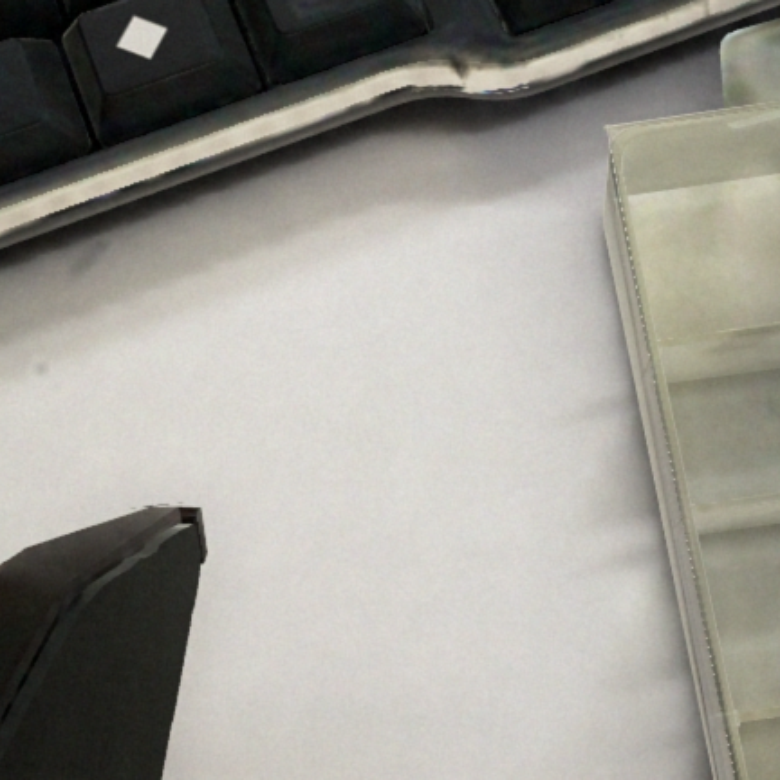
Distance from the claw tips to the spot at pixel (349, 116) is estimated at 0.087 m.
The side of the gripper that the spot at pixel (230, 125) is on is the left.
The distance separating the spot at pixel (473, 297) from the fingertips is 0.068 m.
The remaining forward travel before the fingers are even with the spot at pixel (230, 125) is 0.066 m.
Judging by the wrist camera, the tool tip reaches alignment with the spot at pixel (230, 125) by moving up.
